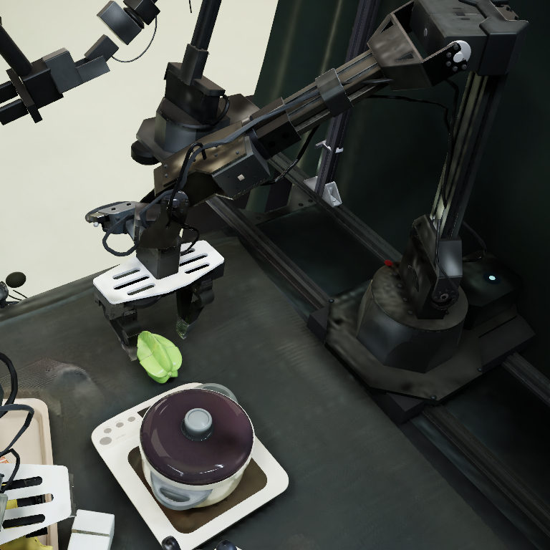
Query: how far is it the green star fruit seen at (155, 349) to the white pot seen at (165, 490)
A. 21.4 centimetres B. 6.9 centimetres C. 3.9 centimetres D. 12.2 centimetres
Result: A
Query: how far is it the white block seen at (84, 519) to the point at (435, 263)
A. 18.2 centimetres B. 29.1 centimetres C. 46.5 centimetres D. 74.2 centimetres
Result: C
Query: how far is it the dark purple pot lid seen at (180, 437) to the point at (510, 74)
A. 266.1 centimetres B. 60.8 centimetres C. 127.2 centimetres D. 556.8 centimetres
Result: B
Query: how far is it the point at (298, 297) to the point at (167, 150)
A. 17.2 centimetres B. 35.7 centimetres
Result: B
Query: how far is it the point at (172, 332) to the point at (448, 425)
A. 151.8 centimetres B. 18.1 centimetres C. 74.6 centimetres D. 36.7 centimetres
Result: D
